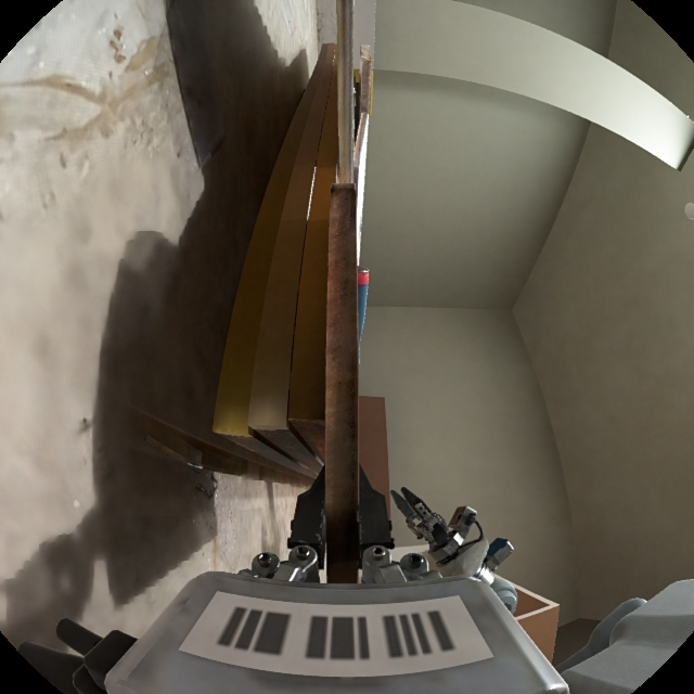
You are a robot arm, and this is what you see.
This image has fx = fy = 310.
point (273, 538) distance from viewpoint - 20.1 in
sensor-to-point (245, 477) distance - 15.5 in
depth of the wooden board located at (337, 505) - 4.6 in
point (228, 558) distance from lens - 11.4 in
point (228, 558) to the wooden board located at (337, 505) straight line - 11.5 in
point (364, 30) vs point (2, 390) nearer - point (2, 390)
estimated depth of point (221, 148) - 11.1 in
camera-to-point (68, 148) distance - 3.5 in
